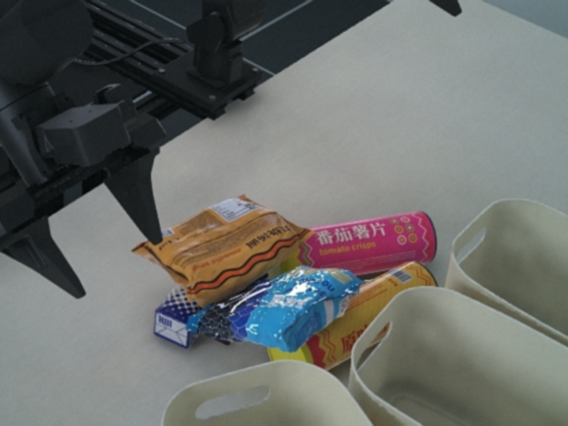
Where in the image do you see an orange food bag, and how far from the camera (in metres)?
[216, 245], 1.176 metres

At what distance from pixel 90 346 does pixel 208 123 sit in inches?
18.09

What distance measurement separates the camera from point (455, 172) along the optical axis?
151.7 cm

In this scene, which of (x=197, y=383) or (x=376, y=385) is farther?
(x=376, y=385)

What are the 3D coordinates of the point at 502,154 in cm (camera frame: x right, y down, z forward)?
(32.1, -8.6, 156.6)

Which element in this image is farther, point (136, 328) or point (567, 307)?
point (567, 307)

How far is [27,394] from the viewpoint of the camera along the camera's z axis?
3.653 feet

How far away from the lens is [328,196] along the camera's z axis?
4.710ft

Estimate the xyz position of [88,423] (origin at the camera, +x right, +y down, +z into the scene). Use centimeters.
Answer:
(-20.3, 21.8, 109.6)

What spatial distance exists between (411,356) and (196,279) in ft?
0.824

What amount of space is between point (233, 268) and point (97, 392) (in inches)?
7.72

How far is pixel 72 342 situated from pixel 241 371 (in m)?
0.273

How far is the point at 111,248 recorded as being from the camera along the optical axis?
1.301 meters

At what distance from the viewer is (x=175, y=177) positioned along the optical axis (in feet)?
4.672

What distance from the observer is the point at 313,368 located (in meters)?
1.004

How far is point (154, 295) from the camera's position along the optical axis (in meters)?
1.250

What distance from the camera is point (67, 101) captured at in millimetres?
836

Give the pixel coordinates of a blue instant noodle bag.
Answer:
[305, 307]
